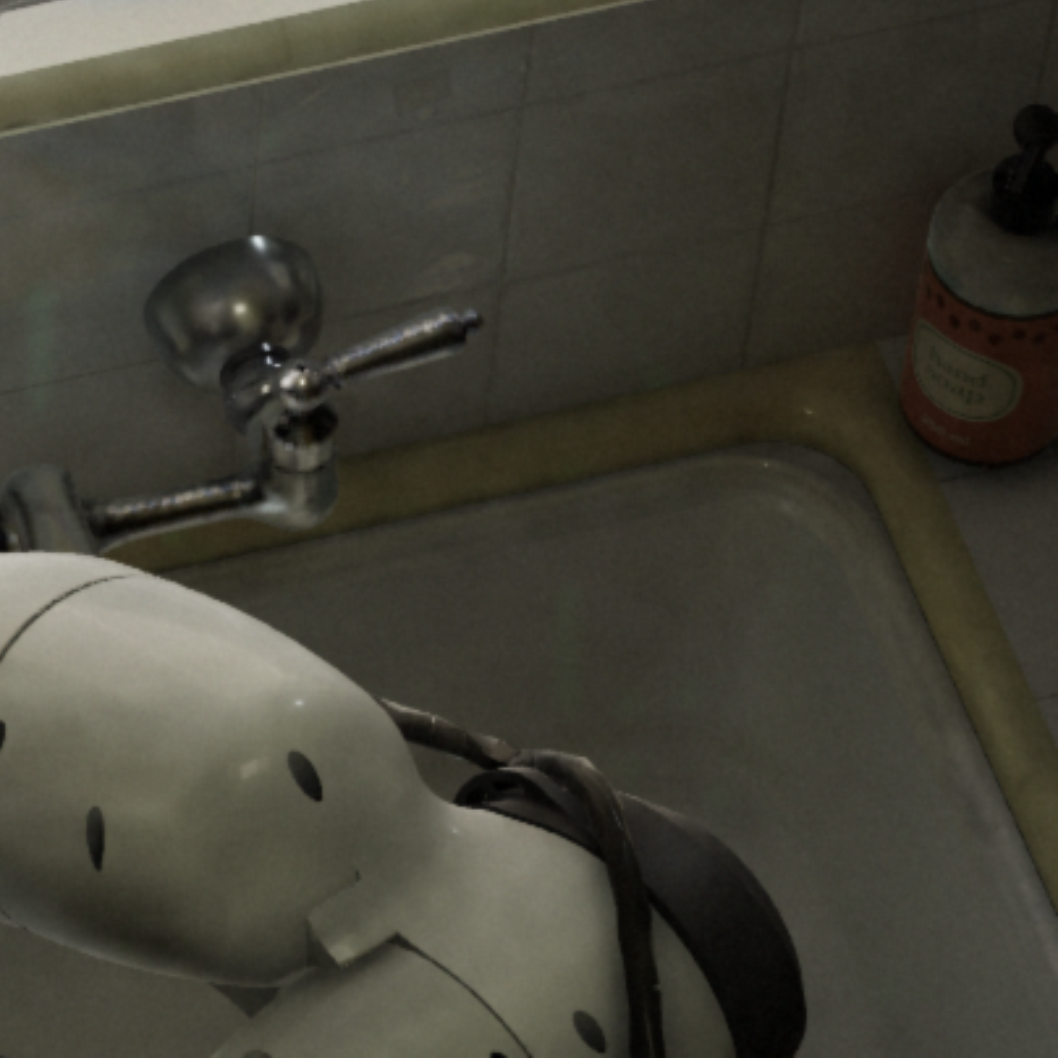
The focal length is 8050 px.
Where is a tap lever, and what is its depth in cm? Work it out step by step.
Position in the image: (443, 326)
Endpoints: (275, 393), (481, 319)
Span in the image = sqrt((481 - 275)**2 + (393 - 319)**2) = 219 px
True span ~ 8.4 cm
Depth = focal length * true span / span in the image = 8050 * 8.4 / 219 = 308.8 cm
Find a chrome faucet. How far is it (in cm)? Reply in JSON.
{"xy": [208, 305], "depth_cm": 307.2}
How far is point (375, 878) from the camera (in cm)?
227.6
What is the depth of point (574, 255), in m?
3.148
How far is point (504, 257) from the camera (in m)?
3.137
